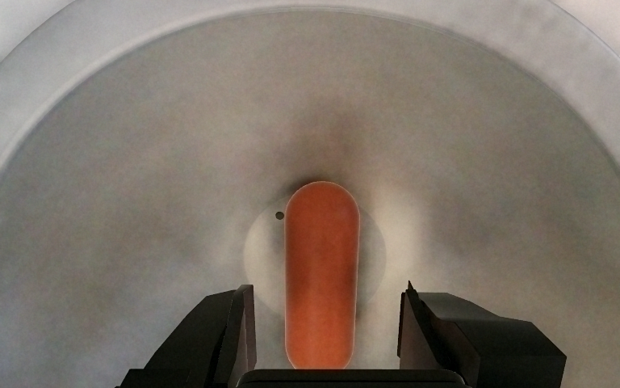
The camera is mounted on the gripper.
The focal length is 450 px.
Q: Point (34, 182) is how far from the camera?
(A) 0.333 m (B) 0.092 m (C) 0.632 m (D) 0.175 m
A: B
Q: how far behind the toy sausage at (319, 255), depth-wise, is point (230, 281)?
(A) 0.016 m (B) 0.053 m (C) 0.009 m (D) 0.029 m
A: D
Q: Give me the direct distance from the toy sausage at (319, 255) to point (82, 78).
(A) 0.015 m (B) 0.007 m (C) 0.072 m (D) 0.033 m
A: C
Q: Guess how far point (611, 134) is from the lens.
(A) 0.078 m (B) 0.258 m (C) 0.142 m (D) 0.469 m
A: A
